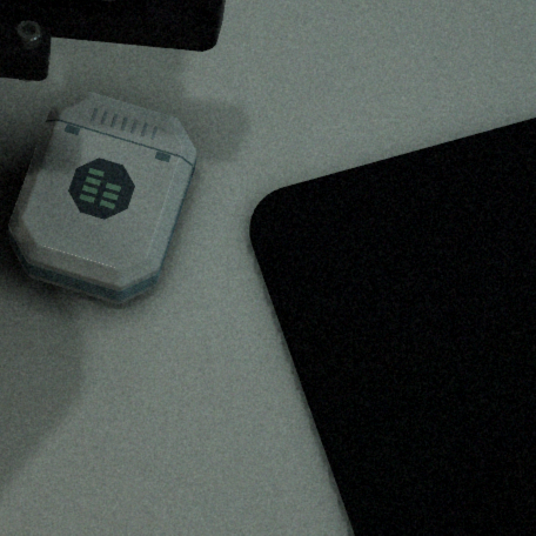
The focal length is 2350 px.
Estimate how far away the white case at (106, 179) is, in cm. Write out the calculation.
Real size: about 5.6 cm
Opposite edges: (71, 290), (131, 104)
Apparent size = sqrt((131 - 71)^2 + (290 - 104)^2) = 195 px
Distance = focal length * real size / apparent size = 2350 * 5.6 / 195 = 67.5 cm
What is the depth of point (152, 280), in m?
0.664
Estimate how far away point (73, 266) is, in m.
0.657
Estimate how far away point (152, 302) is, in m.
0.674
